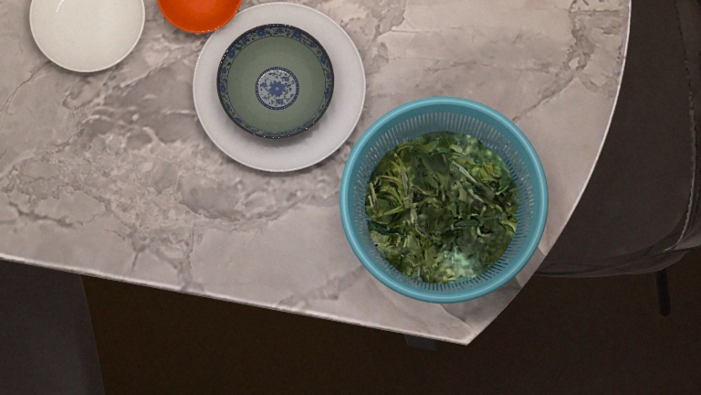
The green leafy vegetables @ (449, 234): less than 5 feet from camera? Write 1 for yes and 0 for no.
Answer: 0
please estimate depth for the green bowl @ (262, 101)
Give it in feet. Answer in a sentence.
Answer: The photo places the green bowl @ (262, 101) at a depth of 9.0 feet.
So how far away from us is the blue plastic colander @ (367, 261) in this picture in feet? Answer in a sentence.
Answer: Relative to the camera, the blue plastic colander @ (367, 261) sits at a depth of 8.6 feet.
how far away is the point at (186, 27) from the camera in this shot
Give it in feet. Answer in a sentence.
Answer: Along the camera's viewing axis, the point at (186, 27) is 8.9 feet out.
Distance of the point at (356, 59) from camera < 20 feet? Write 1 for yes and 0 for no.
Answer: 1
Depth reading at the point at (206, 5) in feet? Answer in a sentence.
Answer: Looking through the camera, the point at (206, 5) is about 9.0 feet away.
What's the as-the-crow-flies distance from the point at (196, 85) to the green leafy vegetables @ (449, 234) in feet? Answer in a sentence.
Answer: Measured point to point, the point at (196, 85) and the green leafy vegetables @ (449, 234) are 1.3 feet apart.
